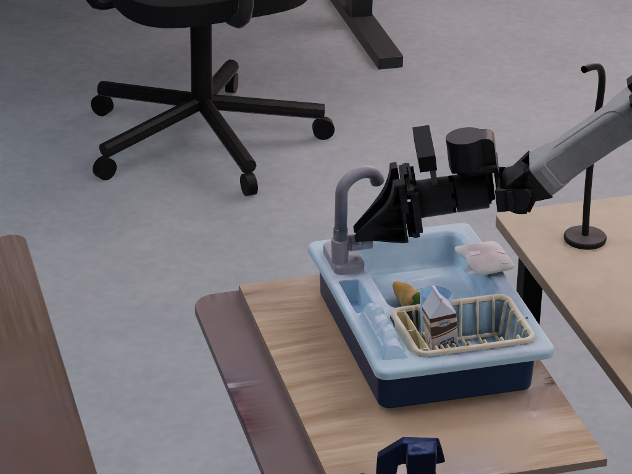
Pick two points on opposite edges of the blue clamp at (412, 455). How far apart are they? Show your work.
True size ~ 9.0 cm
Edges: (377, 455), (443, 455)
Apparent size = 443 - 377 = 66 px
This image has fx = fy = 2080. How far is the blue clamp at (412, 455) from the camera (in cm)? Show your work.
Depth = focal length * true size / apparent size = 2080 * 9.0 / 66 = 283.6 cm
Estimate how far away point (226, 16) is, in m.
4.899
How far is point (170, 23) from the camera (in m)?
4.862
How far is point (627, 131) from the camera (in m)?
2.994
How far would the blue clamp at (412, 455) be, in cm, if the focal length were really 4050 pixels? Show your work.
Depth = focal length * true size / apparent size = 4050 * 9.0 / 66 = 552.3 cm
